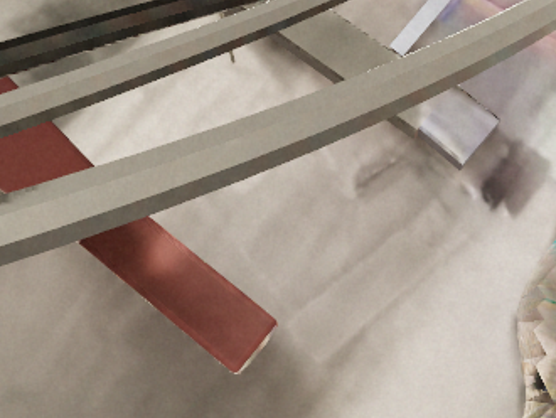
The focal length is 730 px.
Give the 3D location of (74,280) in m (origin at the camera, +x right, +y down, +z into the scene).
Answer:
(-0.245, 0.086, 0.913)

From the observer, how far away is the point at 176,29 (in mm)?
999

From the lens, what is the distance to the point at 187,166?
12.0cm

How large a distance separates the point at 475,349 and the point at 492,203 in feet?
0.603

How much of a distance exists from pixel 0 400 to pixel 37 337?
3.07 inches

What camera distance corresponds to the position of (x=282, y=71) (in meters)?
0.971

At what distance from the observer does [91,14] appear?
1.015 m

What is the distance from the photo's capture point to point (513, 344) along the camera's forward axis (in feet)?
2.798

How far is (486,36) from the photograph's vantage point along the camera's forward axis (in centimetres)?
15.6

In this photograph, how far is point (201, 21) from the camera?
100.1 cm

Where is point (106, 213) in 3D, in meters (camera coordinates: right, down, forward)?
(-0.026, 0.000, 0.115)

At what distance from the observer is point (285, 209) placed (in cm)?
91.8

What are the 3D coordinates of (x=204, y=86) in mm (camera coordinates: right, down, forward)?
(-97, -164, 973)

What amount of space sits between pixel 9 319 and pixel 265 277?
308mm

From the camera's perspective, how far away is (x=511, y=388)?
84.0 cm
